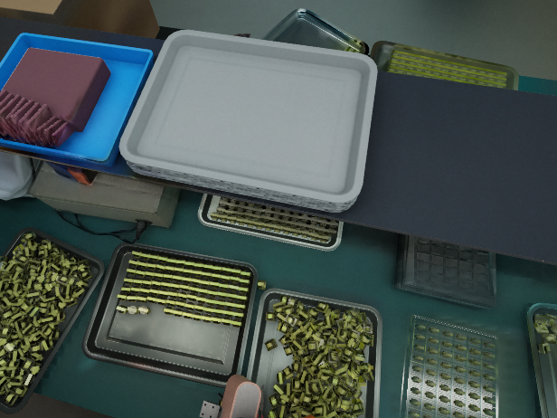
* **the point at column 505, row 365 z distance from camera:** 83.1 centimetres
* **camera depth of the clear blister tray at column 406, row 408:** 77.6 centimetres
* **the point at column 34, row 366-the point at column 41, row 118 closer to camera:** the point at column 41, row 118
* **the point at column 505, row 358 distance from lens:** 83.5 centimetres
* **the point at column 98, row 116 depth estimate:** 60.4 centimetres
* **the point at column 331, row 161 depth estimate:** 54.0 centimetres
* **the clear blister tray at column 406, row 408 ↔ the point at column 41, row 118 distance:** 92.5 centimetres
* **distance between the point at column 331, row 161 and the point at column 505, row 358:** 67.6 centimetres
